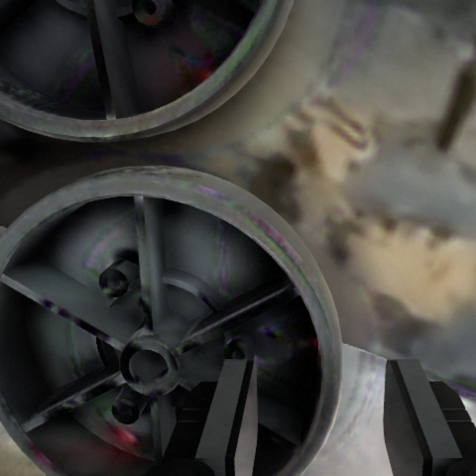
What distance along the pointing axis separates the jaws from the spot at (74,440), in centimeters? about 4.9 cm
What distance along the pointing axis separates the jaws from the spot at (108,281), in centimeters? about 4.6 cm
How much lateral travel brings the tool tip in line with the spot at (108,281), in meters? 0.061 m left
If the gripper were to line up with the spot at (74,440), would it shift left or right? left
